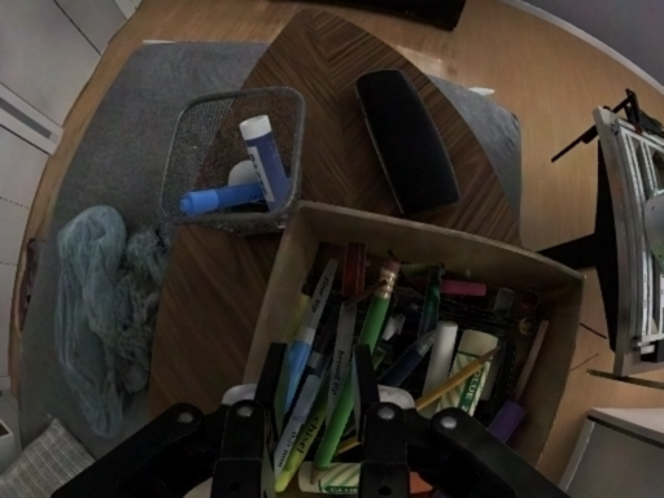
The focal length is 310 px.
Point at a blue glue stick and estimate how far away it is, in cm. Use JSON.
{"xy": [263, 165], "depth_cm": 22.4}
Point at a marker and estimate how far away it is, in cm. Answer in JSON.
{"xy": [306, 330], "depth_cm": 21.5}
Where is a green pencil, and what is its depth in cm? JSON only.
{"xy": [341, 414], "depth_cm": 18.8}
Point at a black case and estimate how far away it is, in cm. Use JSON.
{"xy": [419, 148], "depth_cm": 25.7}
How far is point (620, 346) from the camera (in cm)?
41.4
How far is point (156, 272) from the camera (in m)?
0.695
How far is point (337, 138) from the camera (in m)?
0.303
